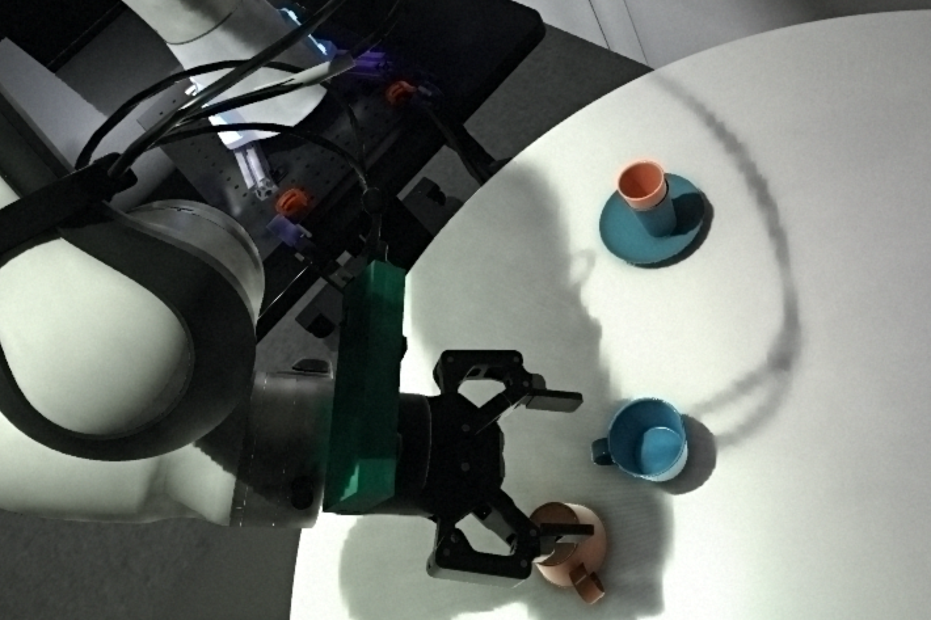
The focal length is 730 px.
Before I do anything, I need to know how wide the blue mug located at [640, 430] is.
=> About 0.059 m across.
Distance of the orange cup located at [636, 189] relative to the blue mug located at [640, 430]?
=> Around 0.206 m.
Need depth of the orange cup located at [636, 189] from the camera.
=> Approximately 0.644 m.
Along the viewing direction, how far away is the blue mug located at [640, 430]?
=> Around 0.570 m.
